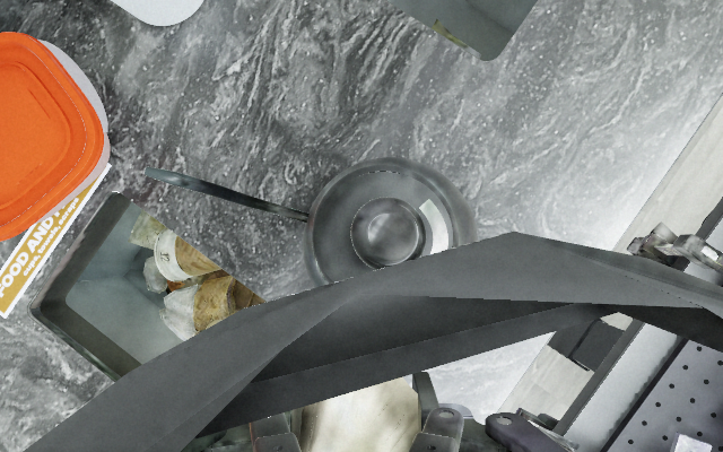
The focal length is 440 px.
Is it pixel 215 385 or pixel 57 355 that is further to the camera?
pixel 57 355

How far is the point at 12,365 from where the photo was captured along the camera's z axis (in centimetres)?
42.9

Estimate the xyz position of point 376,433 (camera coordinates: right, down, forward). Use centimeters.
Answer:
(0.6, 7.7, 16.5)

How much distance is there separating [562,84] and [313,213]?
0.25 m

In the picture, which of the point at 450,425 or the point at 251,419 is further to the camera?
the point at 450,425

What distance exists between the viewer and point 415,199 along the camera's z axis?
0.24 m

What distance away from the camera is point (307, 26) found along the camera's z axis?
0.42 metres

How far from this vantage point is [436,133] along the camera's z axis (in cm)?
40.6

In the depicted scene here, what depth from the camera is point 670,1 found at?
0.40 meters

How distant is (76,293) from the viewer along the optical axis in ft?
2.14

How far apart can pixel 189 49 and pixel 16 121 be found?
6.39 inches

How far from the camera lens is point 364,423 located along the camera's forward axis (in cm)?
16.4

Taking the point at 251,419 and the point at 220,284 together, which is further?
the point at 220,284

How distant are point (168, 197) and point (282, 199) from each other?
0.366 feet

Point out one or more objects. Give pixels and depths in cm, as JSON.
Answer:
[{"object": "orange lidded container", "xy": [103, 162], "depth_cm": 40.9}]

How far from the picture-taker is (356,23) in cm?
41.8

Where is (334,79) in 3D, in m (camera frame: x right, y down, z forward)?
(-0.025, -0.138, 0.417)

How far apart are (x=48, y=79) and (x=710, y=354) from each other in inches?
28.05
